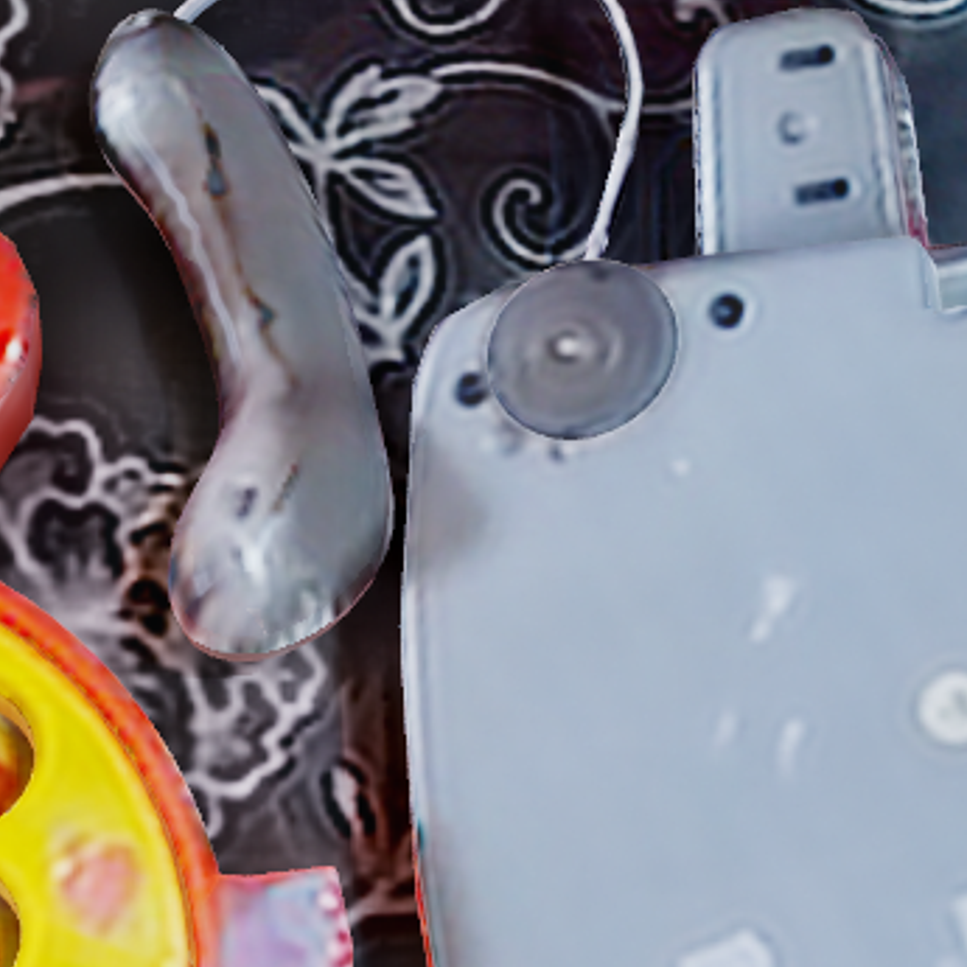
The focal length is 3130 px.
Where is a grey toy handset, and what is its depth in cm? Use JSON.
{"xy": [208, 197], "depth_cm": 48.6}
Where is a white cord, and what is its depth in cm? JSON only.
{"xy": [598, 236], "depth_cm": 49.9}
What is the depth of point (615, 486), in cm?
46.5
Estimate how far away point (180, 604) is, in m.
0.469
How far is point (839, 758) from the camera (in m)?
0.445
